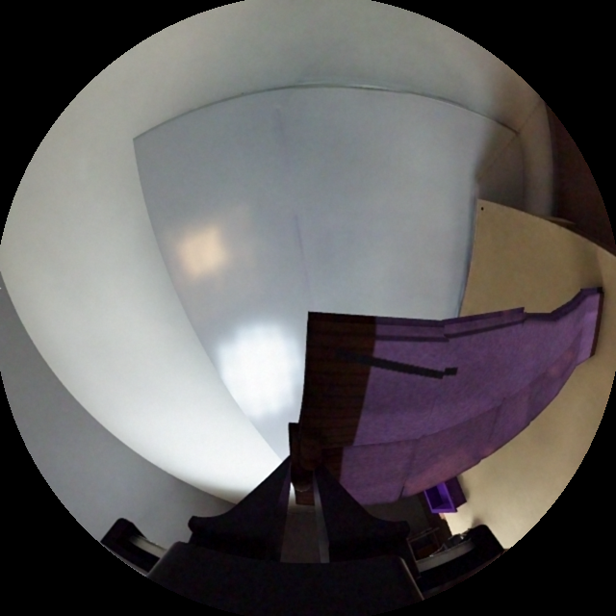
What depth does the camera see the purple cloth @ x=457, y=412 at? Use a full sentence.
In camera coordinates, the purple cloth @ x=457, y=412 has a depth of 11.0 cm.
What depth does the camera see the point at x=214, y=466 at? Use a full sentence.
In camera coordinates, the point at x=214, y=466 has a depth of 90.7 cm.
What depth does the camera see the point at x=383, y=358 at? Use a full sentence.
In camera coordinates, the point at x=383, y=358 has a depth of 10.1 cm.
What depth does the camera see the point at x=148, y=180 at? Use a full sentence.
In camera coordinates, the point at x=148, y=180 has a depth of 28.5 cm.
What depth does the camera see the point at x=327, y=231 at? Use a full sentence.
In camera coordinates, the point at x=327, y=231 has a depth of 40.5 cm.
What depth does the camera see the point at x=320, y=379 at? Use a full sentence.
In camera coordinates, the point at x=320, y=379 has a depth of 10.5 cm.
